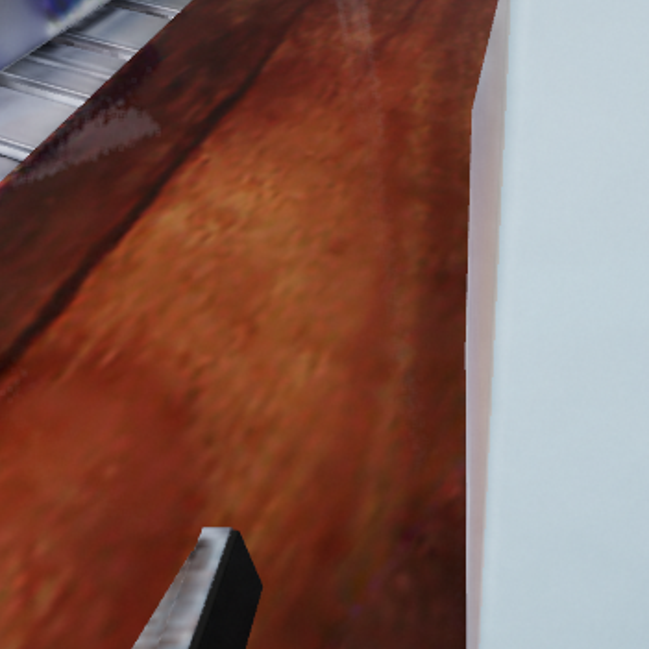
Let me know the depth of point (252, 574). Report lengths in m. 0.105
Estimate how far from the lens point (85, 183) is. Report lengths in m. 0.264
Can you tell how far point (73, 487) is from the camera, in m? 0.180
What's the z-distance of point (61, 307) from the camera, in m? 0.225
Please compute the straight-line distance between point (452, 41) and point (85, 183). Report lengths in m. 0.186
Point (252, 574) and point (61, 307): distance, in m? 0.150
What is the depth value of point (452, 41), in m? 0.287
